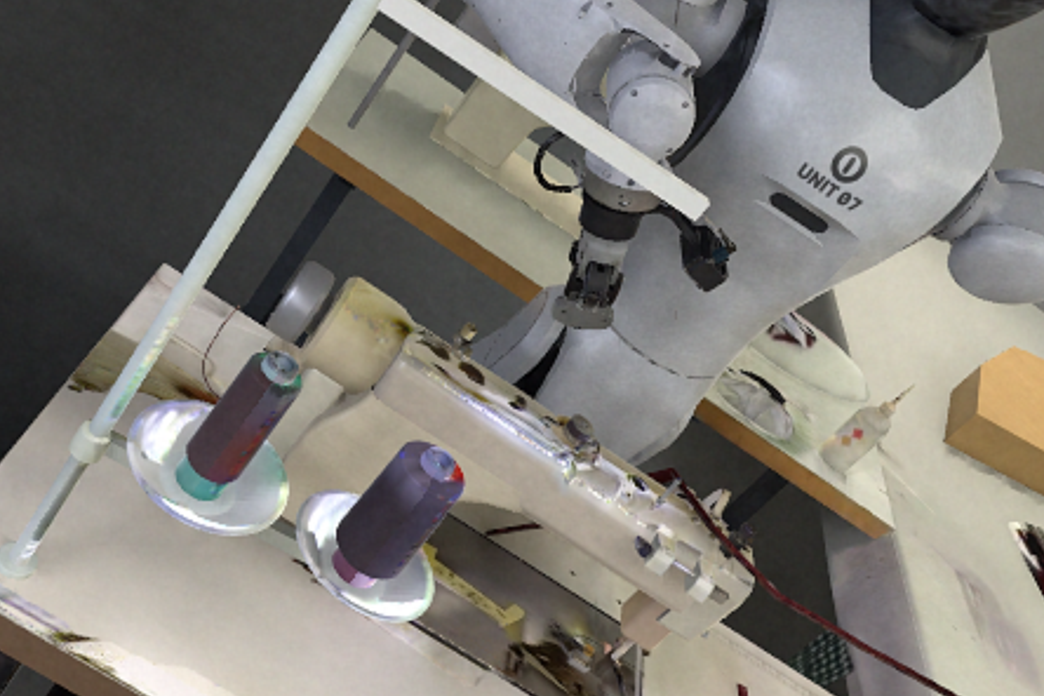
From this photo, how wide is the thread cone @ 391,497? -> Side to side, the width of the thread cone @ 391,497 is about 59 millimetres.
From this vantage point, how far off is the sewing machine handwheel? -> Looking through the camera, the sewing machine handwheel is about 1115 millimetres away.
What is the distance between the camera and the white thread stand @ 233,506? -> From where the picture was taken, the white thread stand @ 233,506 is about 905 millimetres away.
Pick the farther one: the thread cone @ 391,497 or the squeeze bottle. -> Of the thread cone @ 391,497 and the squeeze bottle, the more remote from the camera is the squeeze bottle.
